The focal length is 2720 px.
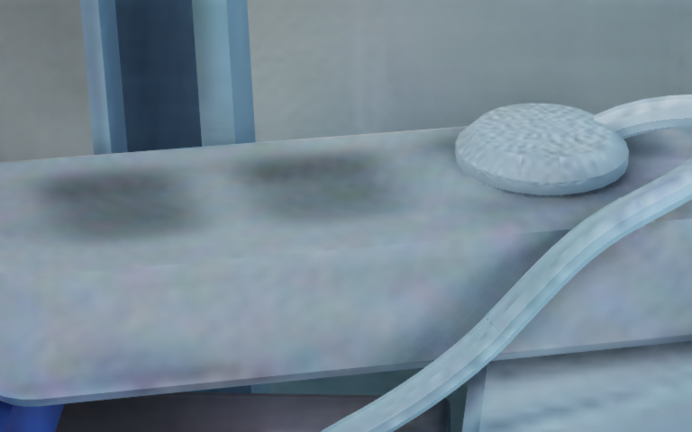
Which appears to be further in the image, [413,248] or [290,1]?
[290,1]

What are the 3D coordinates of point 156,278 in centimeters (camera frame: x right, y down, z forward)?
(-3.8, 1.3, 55.0)

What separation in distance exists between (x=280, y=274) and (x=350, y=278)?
0.015m

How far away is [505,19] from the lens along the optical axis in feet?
2.208

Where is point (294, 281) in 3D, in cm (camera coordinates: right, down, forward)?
(-1.1, 1.3, 55.9)

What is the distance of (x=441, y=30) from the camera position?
676 mm

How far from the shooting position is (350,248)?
1.838ft

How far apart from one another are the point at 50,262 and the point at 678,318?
13.8 centimetres

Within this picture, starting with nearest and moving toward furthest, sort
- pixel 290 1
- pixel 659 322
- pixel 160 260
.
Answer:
pixel 160 260
pixel 659 322
pixel 290 1

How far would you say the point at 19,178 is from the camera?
0.579 m

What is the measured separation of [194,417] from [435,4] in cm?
13.0

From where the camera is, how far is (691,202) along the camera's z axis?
1.916 feet

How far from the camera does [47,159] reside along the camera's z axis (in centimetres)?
58.9

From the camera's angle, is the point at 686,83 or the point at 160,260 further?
the point at 686,83

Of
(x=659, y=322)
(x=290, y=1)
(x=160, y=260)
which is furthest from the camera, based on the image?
(x=290, y=1)

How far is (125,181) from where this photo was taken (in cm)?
58.0

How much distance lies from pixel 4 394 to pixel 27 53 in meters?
0.153

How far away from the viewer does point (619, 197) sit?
58.4cm

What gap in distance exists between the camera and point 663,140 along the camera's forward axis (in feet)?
2.004

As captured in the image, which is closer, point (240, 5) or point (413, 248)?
point (413, 248)

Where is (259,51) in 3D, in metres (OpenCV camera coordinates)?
(-0.022, -0.041, 0.682)

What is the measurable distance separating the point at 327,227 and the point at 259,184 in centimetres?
2.4

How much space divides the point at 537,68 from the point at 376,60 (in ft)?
0.132
